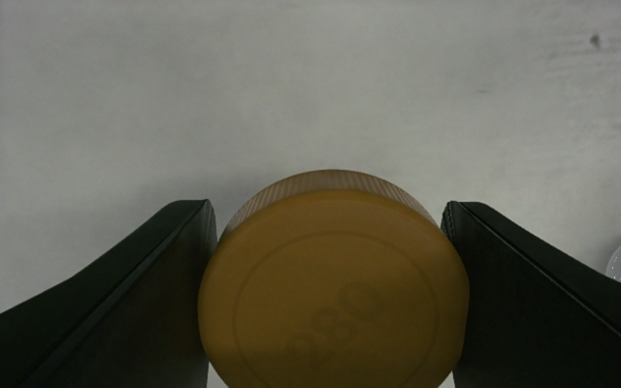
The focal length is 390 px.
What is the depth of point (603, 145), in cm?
19.5
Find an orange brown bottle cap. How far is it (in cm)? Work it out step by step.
Pixel: (379, 293)
Opposite edges: (203, 278), (467, 278)
Size in the image = 467 - 203 = 264 px
Real size ~ 3.6 cm
Depth = focal length * real size / size in the image = 390 * 3.6 / 264 = 5.3 cm
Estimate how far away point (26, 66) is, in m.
0.178
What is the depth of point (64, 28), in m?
0.173
